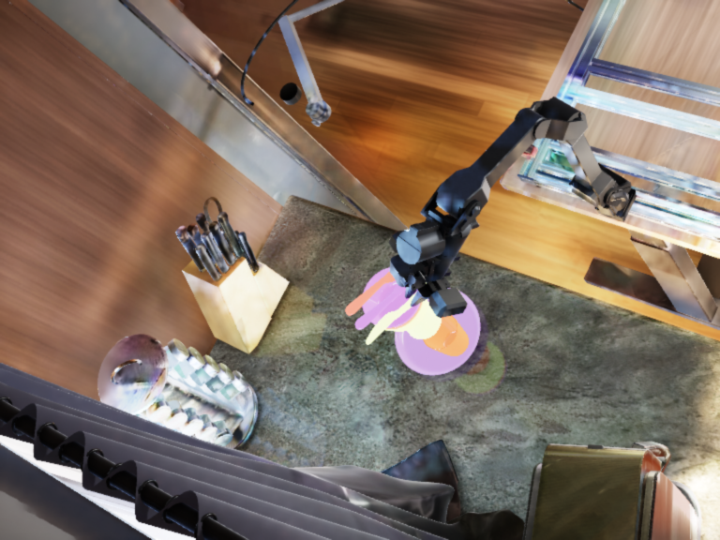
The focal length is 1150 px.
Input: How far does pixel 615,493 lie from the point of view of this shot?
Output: 171 centimeters
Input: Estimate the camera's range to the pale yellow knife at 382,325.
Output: 212 centimeters
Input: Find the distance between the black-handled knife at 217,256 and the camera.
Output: 234 centimeters
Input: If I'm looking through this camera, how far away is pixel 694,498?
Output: 199 centimeters
